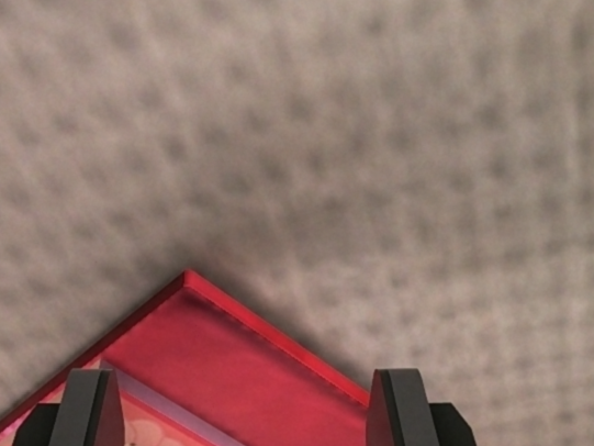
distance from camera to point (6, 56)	4.7 inches
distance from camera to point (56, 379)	6.5 inches
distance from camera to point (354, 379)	7.0 inches
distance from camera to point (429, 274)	6.2 inches
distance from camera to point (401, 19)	4.8 inches
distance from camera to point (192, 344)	6.1 inches
